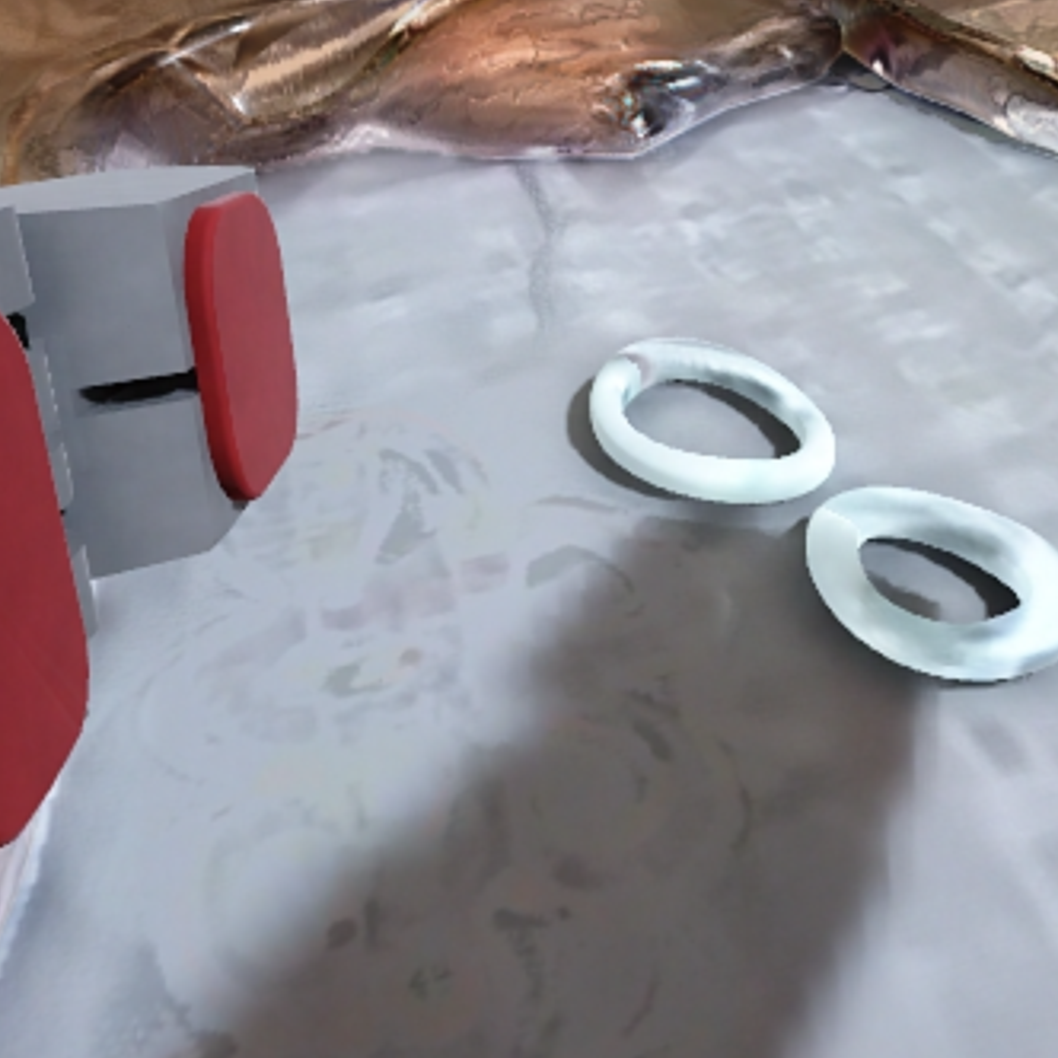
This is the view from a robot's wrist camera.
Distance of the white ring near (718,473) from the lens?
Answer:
20.1 cm
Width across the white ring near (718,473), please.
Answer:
4.8 cm
